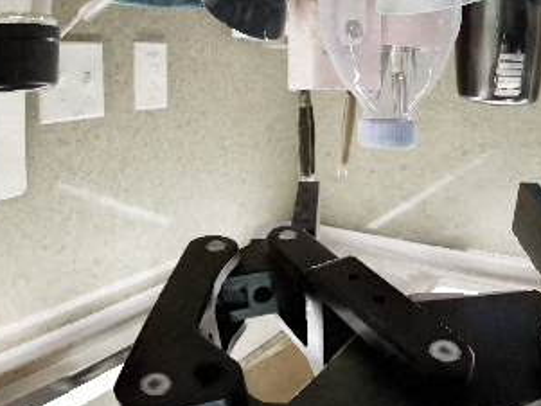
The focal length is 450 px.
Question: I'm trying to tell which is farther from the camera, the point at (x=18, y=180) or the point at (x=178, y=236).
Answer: Seen from the camera, of the point at (x=18, y=180) and the point at (x=178, y=236) the further one is the point at (x=178, y=236).

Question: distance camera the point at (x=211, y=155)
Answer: The camera sees the point at (x=211, y=155) at a depth of 89.3 cm.

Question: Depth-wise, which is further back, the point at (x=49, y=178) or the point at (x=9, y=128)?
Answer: Depth comparison of the point at (x=49, y=178) and the point at (x=9, y=128): the farther is the point at (x=49, y=178).

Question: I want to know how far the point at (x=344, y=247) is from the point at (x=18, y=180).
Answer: The 3D distance between the point at (x=344, y=247) and the point at (x=18, y=180) comes to 77.3 cm.

